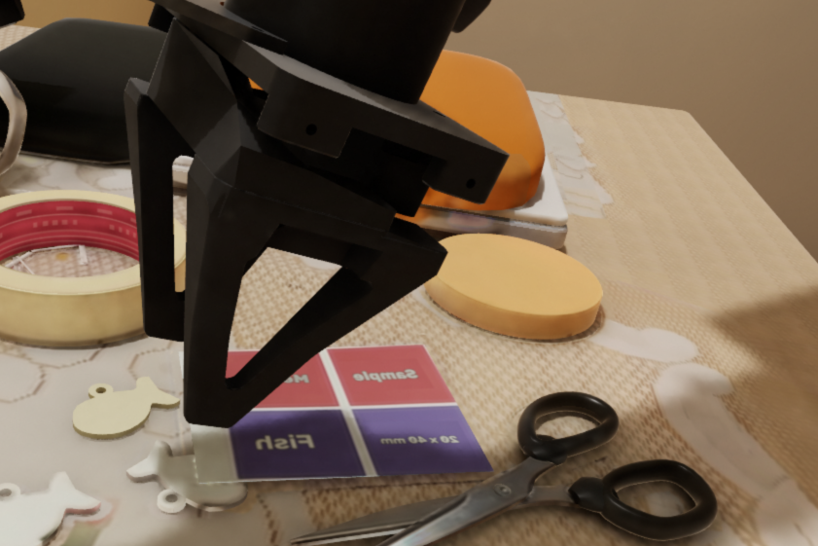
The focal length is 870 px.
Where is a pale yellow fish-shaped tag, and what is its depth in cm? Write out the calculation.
Position in the image: (94, 412)
Opposite edges: (73, 415), (180, 399)
Apparent size = sqrt((180 - 73)**2 + (415 - 399)**2) = 108 px
Physical size ~ 4.0 cm
Depth = focal length * physical size / apparent size = 870 * 4.0 / 108 = 32.2 cm
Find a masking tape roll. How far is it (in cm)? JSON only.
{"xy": [10, 292], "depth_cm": 35.0}
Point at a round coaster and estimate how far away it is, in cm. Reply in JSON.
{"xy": [548, 285], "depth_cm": 43.1}
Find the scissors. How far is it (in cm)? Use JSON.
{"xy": [546, 454], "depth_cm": 32.1}
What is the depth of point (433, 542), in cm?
27.7
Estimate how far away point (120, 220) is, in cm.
43.3
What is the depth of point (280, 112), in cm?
17.8
